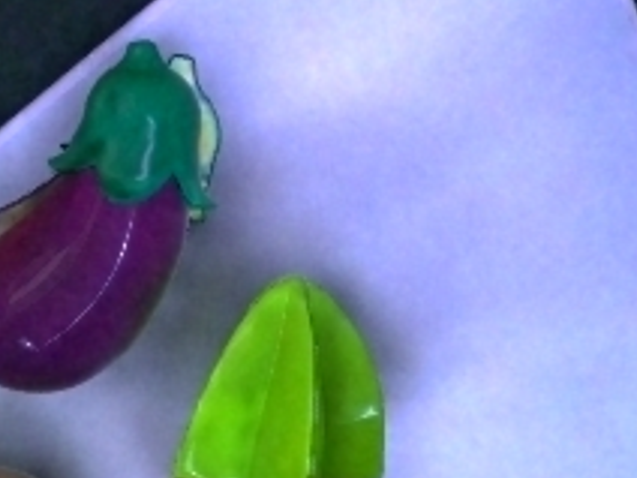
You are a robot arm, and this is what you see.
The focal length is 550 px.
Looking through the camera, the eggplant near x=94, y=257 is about 0.100 metres away.
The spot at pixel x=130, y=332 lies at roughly 0.110 metres from the camera.
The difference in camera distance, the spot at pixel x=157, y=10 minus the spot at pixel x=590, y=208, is -0.022 metres.
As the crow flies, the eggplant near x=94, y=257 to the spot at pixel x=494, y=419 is 0.117 metres.
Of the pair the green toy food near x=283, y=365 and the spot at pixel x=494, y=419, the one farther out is the spot at pixel x=494, y=419.
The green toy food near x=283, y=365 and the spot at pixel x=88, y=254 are 0.045 metres apart.
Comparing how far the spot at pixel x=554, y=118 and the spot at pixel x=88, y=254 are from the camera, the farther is the spot at pixel x=554, y=118.
